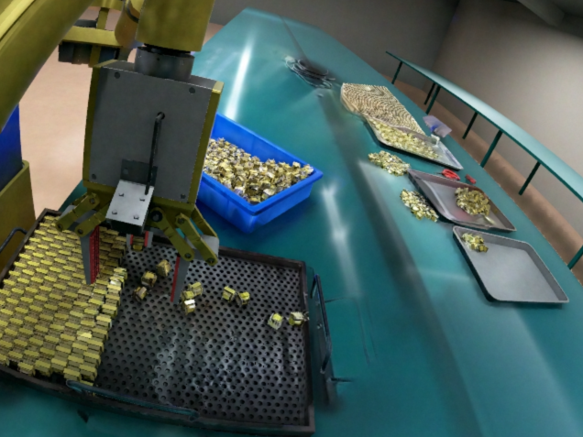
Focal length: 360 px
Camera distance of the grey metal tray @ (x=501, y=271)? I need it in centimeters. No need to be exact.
About 78cm
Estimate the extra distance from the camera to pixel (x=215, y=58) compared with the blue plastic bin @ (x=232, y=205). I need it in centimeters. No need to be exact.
About 97cm
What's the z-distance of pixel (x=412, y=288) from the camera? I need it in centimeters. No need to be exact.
About 62cm
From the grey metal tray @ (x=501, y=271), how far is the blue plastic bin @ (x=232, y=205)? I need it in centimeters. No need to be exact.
About 67cm
